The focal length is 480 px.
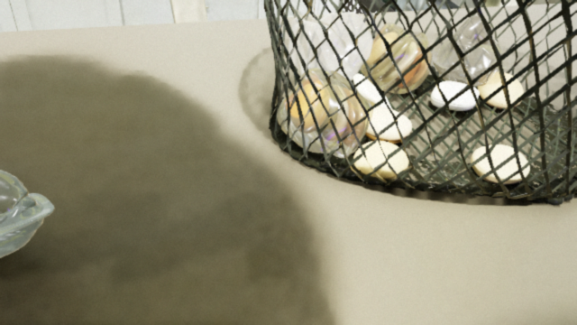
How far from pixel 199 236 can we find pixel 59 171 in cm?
7.3

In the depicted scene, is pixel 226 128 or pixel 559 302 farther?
pixel 226 128

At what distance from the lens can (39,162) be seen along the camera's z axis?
20.7cm

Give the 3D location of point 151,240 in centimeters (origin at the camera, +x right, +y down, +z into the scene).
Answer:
(-5.0, 2.8, 17.5)

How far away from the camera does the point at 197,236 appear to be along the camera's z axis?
178mm

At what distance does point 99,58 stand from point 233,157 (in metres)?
0.13

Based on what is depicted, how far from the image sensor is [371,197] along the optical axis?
0.20m

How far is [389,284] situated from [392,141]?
0.08 meters

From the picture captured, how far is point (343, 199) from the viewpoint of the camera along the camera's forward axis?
0.658ft

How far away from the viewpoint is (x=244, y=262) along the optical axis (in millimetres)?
170

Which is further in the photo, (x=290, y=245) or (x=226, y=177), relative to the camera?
(x=226, y=177)

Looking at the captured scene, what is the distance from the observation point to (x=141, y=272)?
0.536 feet

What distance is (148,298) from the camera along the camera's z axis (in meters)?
0.15

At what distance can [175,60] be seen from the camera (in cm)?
29.4

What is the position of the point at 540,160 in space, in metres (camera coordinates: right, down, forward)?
(0.121, -0.001, 0.233)

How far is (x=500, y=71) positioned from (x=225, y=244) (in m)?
0.11

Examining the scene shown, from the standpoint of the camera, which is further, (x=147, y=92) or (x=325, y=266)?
(x=147, y=92)

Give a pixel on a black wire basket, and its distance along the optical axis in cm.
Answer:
[568,151], 17.8 cm
